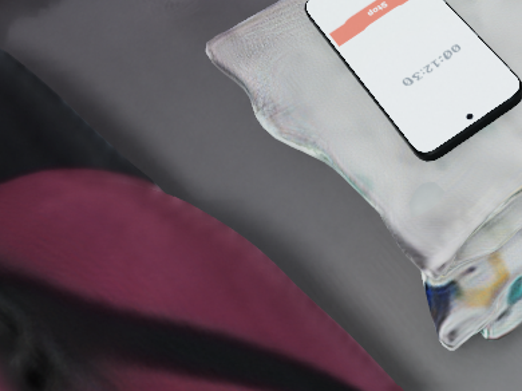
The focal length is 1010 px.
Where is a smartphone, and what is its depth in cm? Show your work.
Position in the image: (430, 39)
Opposite edges: (364, 89), (459, 15)
Apparent size = √((459 - 364)² + (89 - 15)²) = 120 px
Physical size ≈ 7.0 cm
Depth = focal length × physical size / apparent size = 1010 × 7.0 / 120 = 58.9 cm
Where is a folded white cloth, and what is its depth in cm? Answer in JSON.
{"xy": [507, 151], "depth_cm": 53.7}
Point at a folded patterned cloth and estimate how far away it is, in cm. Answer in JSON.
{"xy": [483, 283], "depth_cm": 53.5}
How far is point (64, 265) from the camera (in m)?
0.473
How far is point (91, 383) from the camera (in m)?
0.428
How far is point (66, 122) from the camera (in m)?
0.589
